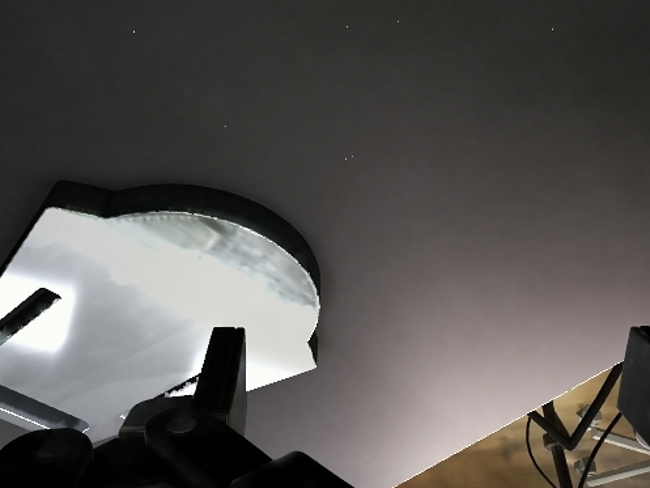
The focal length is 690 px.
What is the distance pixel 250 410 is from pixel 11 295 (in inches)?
7.81

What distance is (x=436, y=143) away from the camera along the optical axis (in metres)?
0.31

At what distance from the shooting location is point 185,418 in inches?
4.33

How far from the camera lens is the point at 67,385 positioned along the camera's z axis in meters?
0.44

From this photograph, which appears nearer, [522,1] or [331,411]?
[522,1]

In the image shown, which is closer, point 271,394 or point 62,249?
point 62,249

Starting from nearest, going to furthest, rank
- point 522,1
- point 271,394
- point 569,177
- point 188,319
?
point 522,1 → point 569,177 → point 188,319 → point 271,394

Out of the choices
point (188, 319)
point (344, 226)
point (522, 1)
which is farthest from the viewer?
point (188, 319)

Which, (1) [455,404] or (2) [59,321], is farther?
(1) [455,404]

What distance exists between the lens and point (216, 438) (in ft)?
0.34

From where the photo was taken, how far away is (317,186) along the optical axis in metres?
0.33

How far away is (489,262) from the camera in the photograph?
0.37 m

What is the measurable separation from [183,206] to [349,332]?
150mm

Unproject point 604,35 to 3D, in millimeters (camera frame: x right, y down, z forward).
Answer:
(108, -81, 269)

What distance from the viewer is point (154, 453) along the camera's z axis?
4.16 inches

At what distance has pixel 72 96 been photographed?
11.68 inches

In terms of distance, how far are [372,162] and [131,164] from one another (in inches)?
4.47

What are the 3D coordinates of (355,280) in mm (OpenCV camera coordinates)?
(17, 20, 387)

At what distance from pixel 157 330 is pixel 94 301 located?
0.04 meters

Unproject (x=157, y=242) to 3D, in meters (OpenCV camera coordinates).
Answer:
(-0.082, -0.001, 0.337)

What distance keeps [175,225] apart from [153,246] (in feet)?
0.07

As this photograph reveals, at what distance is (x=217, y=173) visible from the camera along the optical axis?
32.9 cm

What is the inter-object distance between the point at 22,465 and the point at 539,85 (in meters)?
0.25
